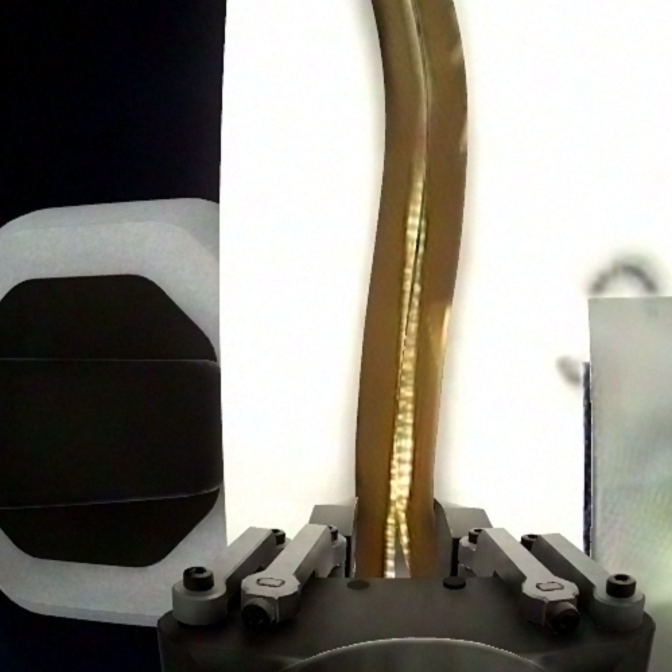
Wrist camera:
* **the brown strip seen at [397, 451] depth (from camera):** 9 in
* **Distance (pixel [379, 112], the brown strip seen at [397, 451]):** 5 in
* **camera-nearest of pixel [379, 112] and pixel [391, 659]:** pixel [391, 659]
* **pixel [529, 11] camera depth:** 9 in
* **pixel [492, 229] observed depth:** 9 in
* **straight-line distance pixel [391, 659] to pixel [621, 109]:** 9 in
